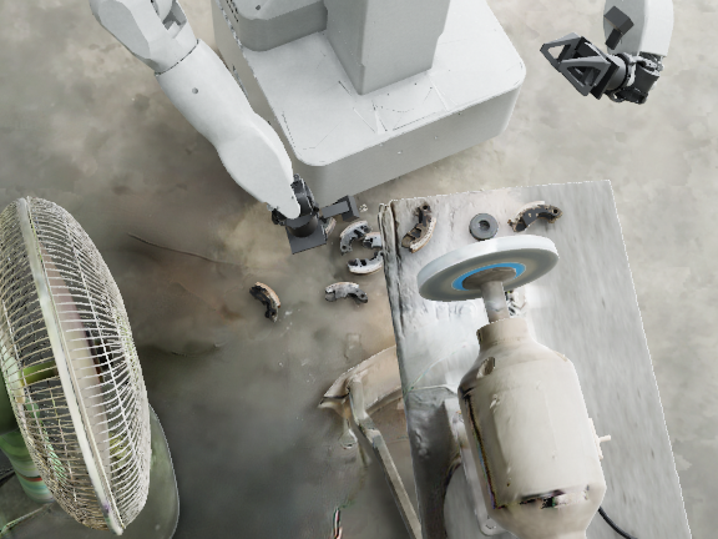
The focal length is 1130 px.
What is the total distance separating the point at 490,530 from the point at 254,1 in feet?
3.520

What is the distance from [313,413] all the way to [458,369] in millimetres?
523

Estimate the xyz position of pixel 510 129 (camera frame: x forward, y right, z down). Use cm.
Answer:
(245.4, 32.9, -30.5)

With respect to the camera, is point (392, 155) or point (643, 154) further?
point (643, 154)

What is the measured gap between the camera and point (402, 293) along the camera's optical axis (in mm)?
1784

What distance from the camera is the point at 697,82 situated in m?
2.527

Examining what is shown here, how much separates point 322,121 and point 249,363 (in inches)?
19.44

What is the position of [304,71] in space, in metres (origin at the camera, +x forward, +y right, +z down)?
(2.201, -0.106, -0.386)

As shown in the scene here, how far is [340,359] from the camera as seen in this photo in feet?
7.318

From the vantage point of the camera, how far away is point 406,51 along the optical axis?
211.8cm

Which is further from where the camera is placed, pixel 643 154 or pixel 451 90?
pixel 643 154

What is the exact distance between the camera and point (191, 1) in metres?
2.535

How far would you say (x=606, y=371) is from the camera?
175.1cm

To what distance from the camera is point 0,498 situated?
2030mm

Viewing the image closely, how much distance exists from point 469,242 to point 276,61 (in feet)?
2.077

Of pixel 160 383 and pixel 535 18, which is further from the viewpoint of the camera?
pixel 535 18

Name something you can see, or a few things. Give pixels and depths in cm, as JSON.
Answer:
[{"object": "grey grinding wheel", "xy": [497, 276], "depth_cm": 160.2}, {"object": "beige grinder motor", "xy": [547, 438], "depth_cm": 146.8}]

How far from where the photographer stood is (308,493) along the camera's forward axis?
2.126 metres
